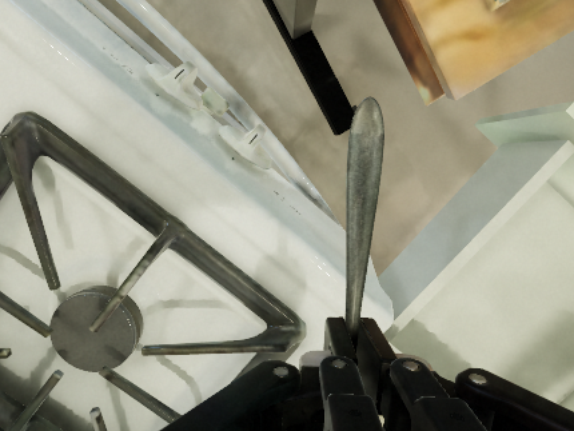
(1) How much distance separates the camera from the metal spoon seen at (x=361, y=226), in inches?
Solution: approximately 6.0 in
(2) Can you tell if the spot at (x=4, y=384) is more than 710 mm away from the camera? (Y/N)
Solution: N
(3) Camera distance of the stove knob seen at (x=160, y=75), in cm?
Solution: approximately 31.7 cm
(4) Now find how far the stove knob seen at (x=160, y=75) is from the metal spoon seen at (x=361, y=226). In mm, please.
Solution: approximately 237 mm
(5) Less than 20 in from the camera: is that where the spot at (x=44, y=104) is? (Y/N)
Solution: Y
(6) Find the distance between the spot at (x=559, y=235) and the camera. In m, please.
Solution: approximately 0.475 m
